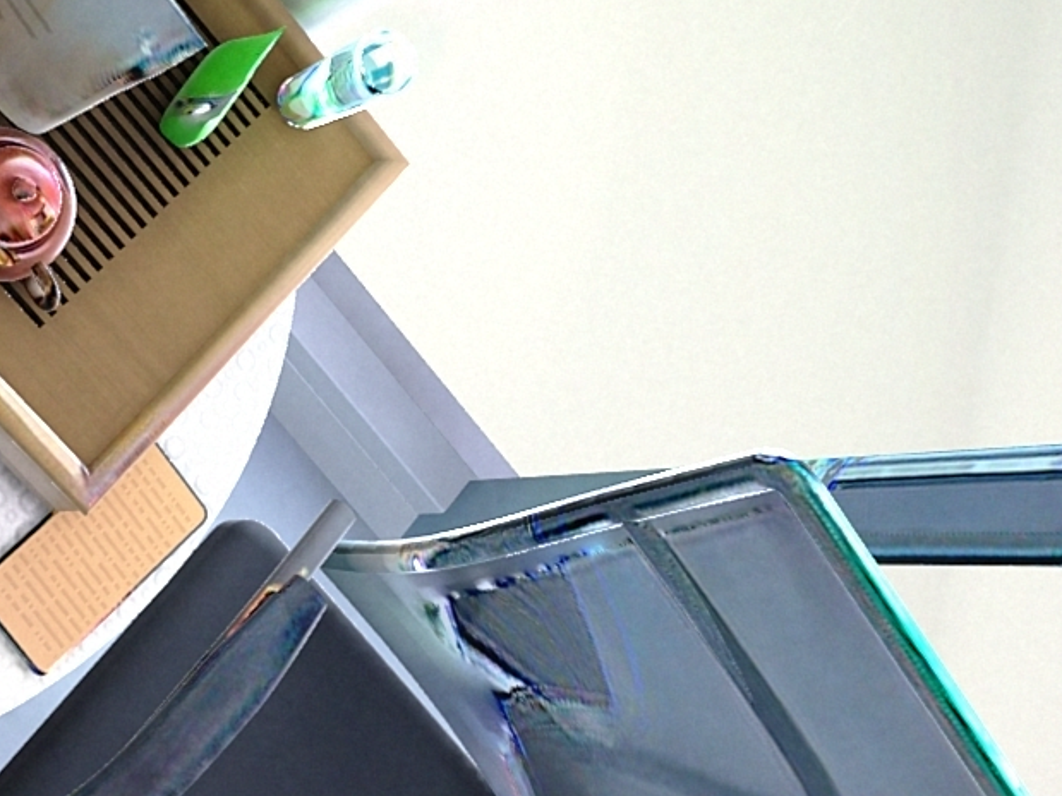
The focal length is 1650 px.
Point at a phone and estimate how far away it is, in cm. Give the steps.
Location: (66, 566)
Opposite edges: (1, 634), (180, 473)
Span in the image = √((180 − 1)² + (634 − 473)²) = 241 px
Actual span ≈ 14.9 cm
Distance from the camera = focal length × actual span / span in the image = 1650 × 14.9 / 241 = 102.0 cm
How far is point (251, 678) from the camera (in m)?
1.073
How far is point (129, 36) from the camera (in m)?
0.856
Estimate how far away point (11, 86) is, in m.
0.927
